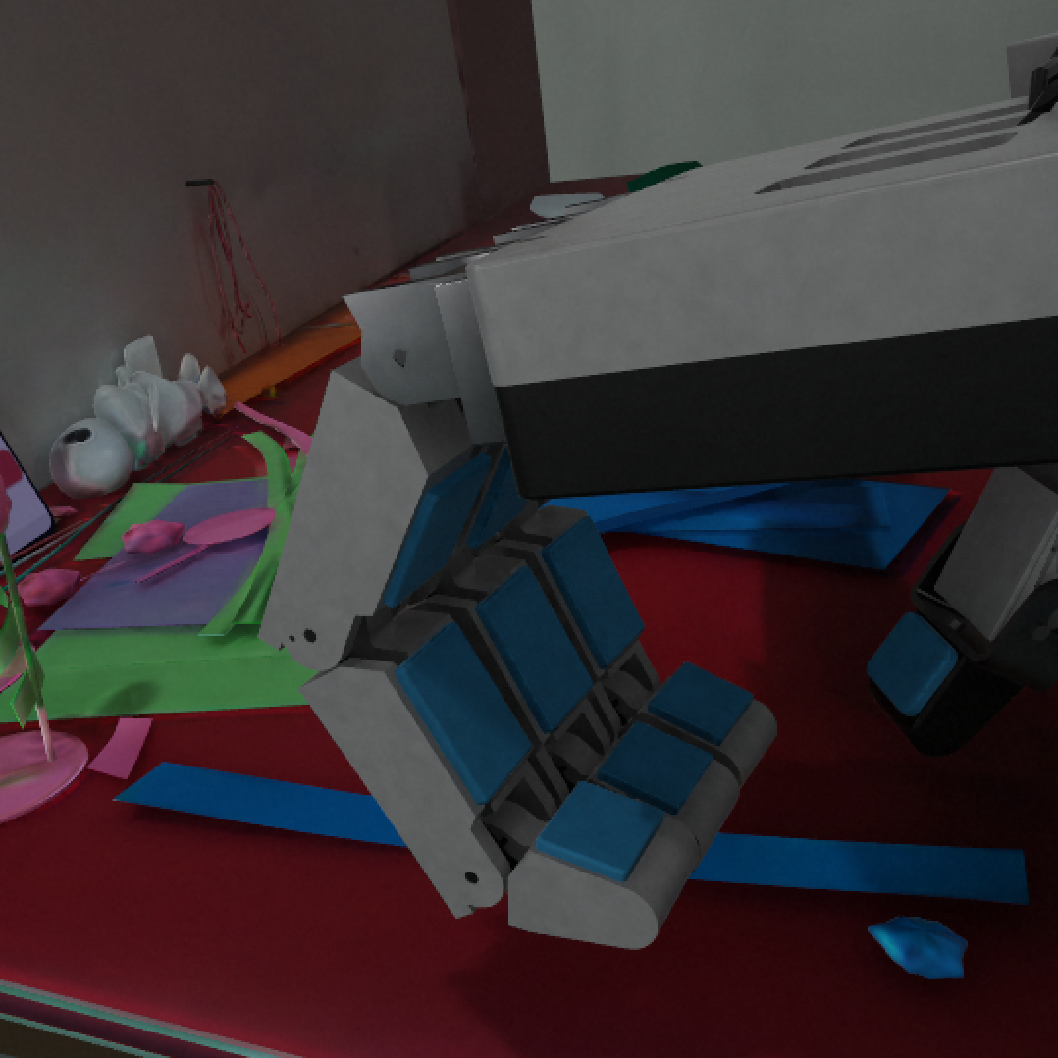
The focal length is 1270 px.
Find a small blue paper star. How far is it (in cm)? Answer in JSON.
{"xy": [903, 939], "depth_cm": 29.6}
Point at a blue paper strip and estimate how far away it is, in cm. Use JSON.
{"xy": [815, 864], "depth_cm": 33.0}
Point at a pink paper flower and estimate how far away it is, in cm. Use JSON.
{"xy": [16, 784], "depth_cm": 43.1}
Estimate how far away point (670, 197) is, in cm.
21.2
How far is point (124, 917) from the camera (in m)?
0.361
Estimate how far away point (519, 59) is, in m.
1.401
